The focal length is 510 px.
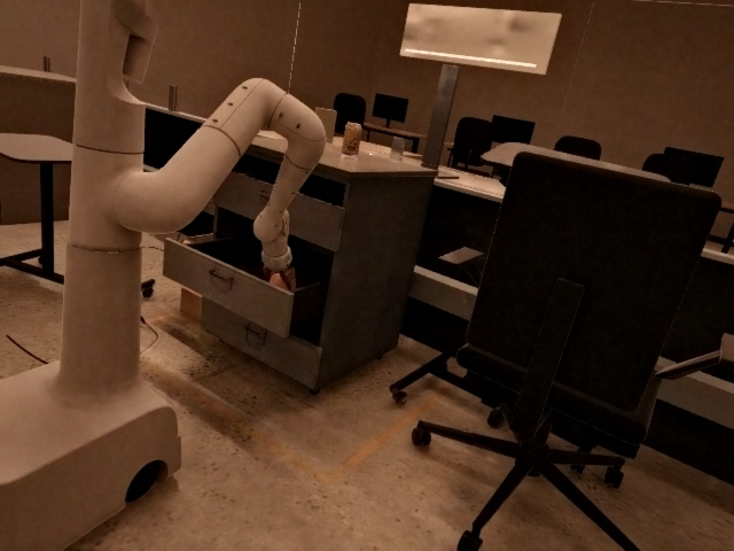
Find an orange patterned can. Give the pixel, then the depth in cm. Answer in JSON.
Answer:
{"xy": [352, 133], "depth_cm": 195.3}

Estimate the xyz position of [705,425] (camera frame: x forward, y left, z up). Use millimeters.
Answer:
(1783, -1180, -521)

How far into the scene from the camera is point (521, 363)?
124.4 centimetres

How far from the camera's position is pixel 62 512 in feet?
3.543

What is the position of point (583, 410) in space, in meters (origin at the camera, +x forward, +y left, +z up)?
(1.259, -0.531, -0.331)

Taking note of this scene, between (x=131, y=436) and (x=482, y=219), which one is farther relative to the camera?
(x=482, y=219)

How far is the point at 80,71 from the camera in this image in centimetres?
103.0

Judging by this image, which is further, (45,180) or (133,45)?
(45,180)

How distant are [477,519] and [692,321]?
1038mm

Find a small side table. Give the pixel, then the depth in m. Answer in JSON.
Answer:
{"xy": [21, 146], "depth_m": 2.038}

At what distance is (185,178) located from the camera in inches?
42.88

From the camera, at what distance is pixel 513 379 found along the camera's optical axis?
1.348 meters

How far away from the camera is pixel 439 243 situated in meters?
2.245

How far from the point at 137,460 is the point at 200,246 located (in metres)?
0.858

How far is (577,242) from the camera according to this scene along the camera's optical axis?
1.124 metres

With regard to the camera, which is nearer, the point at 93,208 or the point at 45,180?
the point at 93,208

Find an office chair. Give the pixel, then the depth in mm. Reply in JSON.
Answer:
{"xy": [578, 340], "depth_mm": 1158}

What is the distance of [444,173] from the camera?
119.22 inches

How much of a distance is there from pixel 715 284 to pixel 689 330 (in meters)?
0.176

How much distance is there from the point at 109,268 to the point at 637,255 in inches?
44.77
